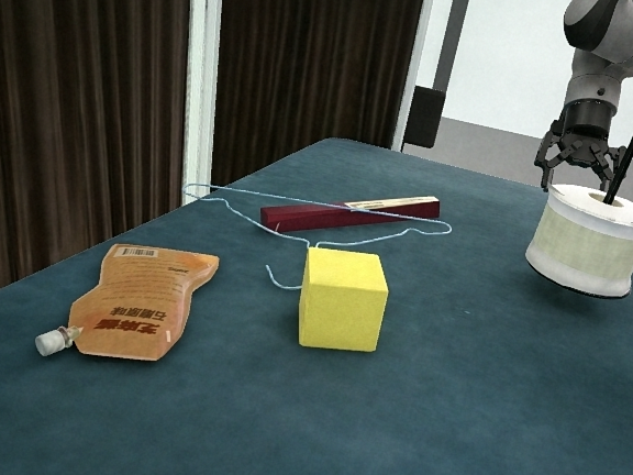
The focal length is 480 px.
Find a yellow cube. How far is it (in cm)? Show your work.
Location: (345, 305)
Edges: (337, 348), (349, 252)
Size in the image = √((349 - 337)² + (348 - 252)²) = 97 px
True size ≈ 9.4 cm
Distance from the camera = focal length × true size / size in the image = 480 × 9.4 / 97 = 46.5 cm
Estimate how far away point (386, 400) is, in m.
0.403
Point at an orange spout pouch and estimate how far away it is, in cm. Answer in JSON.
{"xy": [136, 324], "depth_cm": 40.5}
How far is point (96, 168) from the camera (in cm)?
72.7
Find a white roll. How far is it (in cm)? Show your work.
Location: (588, 231)
Edges: (577, 289), (605, 204)
Size in the image = √((605 - 577)² + (289 - 204)²) = 89 px
True size ≈ 10.5 cm
Distance from the camera = focal length × true size / size in the image = 480 × 10.5 / 89 = 56.6 cm
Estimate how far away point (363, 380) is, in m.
0.420
